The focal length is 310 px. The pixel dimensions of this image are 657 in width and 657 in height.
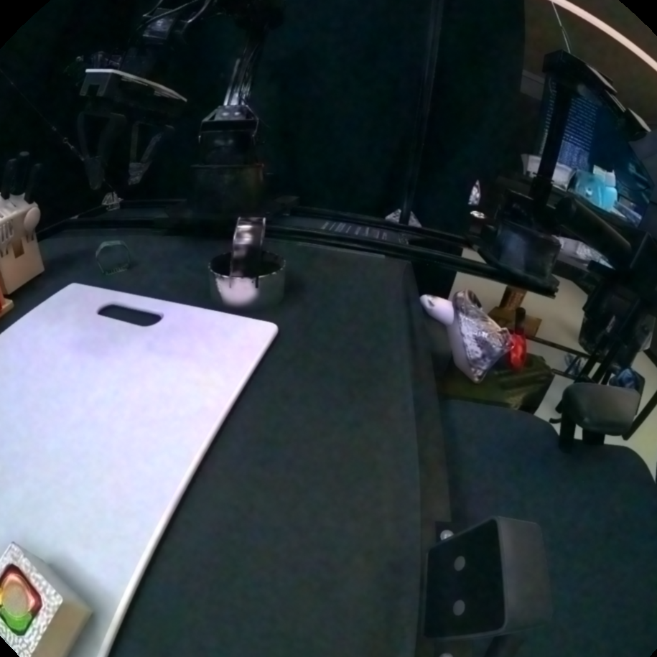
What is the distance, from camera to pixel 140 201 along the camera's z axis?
0.626 metres

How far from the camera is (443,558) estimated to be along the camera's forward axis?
8.9cm

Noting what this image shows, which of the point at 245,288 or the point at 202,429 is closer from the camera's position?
the point at 202,429

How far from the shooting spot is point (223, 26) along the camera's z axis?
16.27 inches

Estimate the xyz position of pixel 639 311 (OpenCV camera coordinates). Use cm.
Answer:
(25.1, -1.8, 15.6)

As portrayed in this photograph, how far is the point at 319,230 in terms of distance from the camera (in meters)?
0.445

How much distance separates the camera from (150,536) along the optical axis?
94mm

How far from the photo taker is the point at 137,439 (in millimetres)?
135

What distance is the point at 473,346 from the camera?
0.442m

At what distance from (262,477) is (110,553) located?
8.4 centimetres

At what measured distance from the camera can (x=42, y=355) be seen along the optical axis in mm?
171

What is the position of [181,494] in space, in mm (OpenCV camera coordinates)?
(-69, 76, 117)

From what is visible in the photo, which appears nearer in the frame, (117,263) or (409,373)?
(409,373)

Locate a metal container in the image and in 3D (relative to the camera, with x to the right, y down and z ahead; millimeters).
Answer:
(257,289), at (-60, -34, 254)

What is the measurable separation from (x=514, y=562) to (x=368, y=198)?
64.9 cm

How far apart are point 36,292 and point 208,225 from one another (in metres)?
0.267

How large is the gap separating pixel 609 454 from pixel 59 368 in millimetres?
734

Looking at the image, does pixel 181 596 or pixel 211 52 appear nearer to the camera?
pixel 181 596
